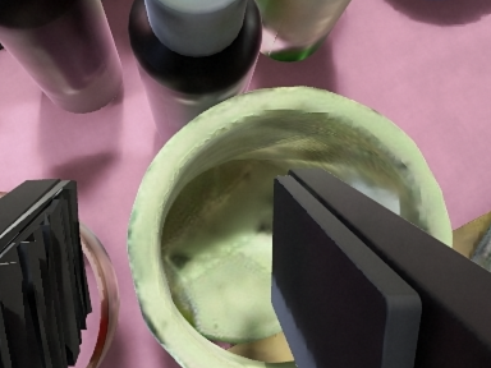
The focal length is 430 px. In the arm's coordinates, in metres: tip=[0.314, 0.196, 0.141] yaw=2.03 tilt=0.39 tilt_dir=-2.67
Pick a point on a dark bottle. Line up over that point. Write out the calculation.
Dark bottle: pixel (23, 5)
Spot straight below the gripper: (181, 242)
Offset right in the picture ≈ -0.033 m
Offset up in the picture ≈ 0.057 m
Picture right, in the arm's axes = (cos(yaw), sin(yaw)) = (cos(2.03), sin(2.03)) = (-0.443, 0.896)
Picture up, in the arm's axes = (-sin(yaw), cos(yaw)) = (-0.896, -0.443)
Move = offset right × picture right + offset up × picture up = -0.033 × (-0.443, 0.896) + 0.057 × (-0.896, -0.443) = (-0.036, -0.055) m
Target = tip + move = (0.314, 0.196) + (-0.036, -0.055) = (0.278, 0.141) m
Distance to move = √((-0.036)² + (-0.055)²) = 0.066 m
Lined up before moving (within 0.02 m)? 0.066 ≥ 0.02, so no
